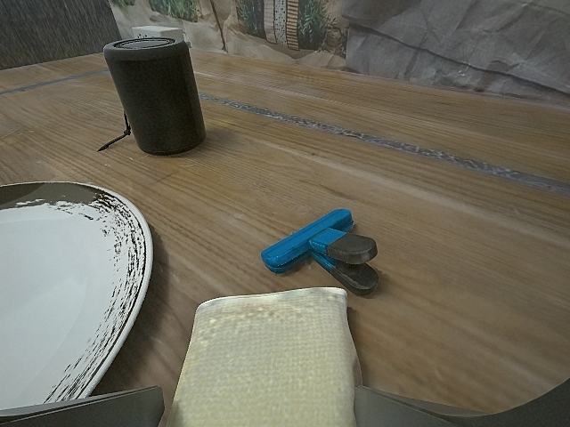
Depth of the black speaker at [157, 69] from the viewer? Approximately 26.9 centimetres
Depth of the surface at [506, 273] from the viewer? Approximately 18.9 centimetres
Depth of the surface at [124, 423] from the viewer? Approximately 8.5 centimetres
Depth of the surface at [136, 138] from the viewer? Approximately 31.9 centimetres
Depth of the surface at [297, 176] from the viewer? Approximately 28.6 centimetres
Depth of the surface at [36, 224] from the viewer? Approximately 23.2 centimetres
